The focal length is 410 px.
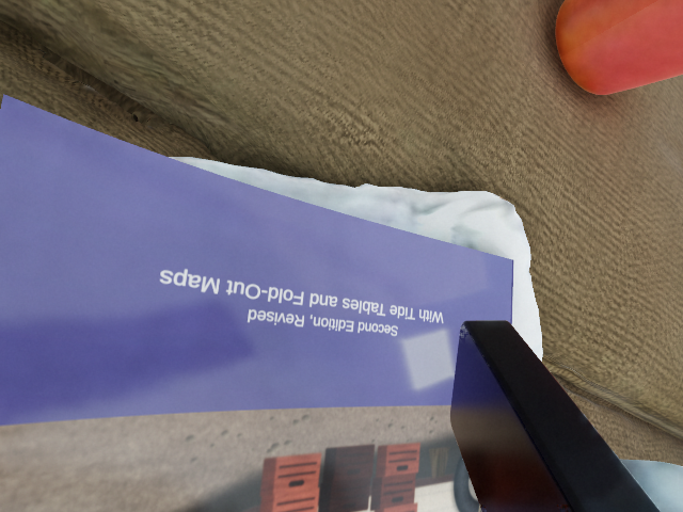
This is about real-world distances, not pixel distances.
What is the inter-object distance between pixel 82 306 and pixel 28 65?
0.342 feet

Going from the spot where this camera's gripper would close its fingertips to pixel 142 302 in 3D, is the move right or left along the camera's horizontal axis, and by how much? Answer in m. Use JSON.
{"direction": "left", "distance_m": 0.017}

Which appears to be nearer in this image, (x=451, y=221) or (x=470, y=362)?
(x=470, y=362)

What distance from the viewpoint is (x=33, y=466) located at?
0.231 ft

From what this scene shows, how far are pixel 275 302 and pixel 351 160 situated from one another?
7.8 cm

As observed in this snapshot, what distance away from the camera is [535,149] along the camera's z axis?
189 millimetres

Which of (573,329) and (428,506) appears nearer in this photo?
(428,506)

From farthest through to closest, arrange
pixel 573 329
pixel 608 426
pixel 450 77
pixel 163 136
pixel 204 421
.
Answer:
pixel 608 426 → pixel 573 329 → pixel 450 77 → pixel 163 136 → pixel 204 421

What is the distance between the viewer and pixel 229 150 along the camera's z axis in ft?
0.52

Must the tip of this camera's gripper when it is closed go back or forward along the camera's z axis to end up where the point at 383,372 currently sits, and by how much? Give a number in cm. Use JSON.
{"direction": "forward", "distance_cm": 3.7}

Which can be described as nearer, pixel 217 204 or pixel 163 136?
pixel 217 204

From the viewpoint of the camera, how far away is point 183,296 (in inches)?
3.50

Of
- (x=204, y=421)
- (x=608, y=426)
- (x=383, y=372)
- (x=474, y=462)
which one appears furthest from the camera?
(x=608, y=426)

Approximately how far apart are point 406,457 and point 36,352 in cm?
9.8

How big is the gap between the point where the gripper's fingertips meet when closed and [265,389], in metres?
0.02

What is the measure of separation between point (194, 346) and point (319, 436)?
0.04m

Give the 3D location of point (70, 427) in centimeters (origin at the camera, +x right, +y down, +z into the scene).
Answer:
(-4.9, 3.1, 7.4)

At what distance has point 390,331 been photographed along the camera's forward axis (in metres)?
0.12

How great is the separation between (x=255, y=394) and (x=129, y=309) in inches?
1.38

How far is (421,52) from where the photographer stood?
17.0 cm

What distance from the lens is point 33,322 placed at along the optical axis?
0.232 feet

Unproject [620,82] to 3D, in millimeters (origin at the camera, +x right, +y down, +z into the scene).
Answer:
(134, -83, 199)

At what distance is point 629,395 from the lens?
0.23 meters

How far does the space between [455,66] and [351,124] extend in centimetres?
5.5

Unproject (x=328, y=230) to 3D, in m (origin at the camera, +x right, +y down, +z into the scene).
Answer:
(-0.004, -0.007, 0.114)

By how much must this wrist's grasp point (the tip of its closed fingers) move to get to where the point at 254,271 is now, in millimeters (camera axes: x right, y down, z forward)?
(2, -12, 16)

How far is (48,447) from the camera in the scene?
0.236 ft
